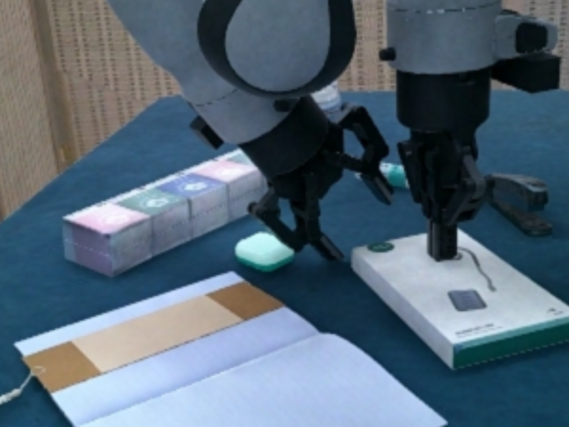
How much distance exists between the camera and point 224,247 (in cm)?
82.7

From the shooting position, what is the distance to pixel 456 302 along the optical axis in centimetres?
64.7

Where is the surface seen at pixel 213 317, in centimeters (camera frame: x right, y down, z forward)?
(-6.0, 8.7, 67.6)

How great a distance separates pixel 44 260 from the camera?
0.82 m

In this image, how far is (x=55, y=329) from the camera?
69.2 centimetres

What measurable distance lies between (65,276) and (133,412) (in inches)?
10.84

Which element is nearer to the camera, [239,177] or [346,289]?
[346,289]

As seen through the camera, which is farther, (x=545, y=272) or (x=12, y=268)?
(x=12, y=268)

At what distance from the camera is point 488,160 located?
3.353 ft

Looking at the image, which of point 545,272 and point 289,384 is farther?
point 545,272

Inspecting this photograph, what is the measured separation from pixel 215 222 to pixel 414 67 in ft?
1.06

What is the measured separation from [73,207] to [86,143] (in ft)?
3.36

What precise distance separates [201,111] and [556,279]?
344 mm

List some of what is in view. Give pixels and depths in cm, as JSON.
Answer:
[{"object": "earbud case", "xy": [260, 257], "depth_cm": 76.0}, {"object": "open white notebook", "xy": [175, 426], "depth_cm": 53.1}, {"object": "black stapler", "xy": [526, 196], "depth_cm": 80.1}, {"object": "white box", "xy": [465, 289], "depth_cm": 66.6}]

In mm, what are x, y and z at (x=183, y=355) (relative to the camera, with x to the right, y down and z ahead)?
(-79, 110, 625)

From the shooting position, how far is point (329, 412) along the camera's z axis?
0.55 m

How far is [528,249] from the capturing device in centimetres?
77.9

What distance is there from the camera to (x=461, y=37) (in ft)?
1.98
